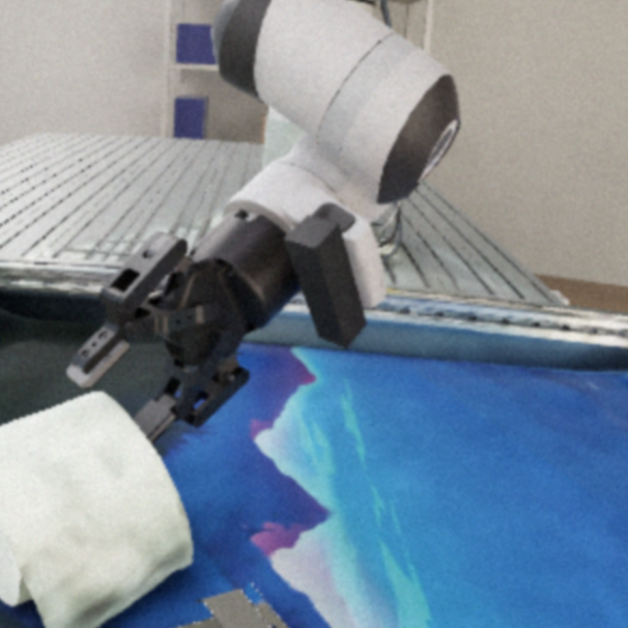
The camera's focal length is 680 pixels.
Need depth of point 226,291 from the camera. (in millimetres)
449 millimetres
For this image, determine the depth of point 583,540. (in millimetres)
479 millimetres
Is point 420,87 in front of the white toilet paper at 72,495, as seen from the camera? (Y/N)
N
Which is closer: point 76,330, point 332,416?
point 332,416
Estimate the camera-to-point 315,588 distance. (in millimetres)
405 millimetres
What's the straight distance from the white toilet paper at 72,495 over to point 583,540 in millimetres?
378 millimetres
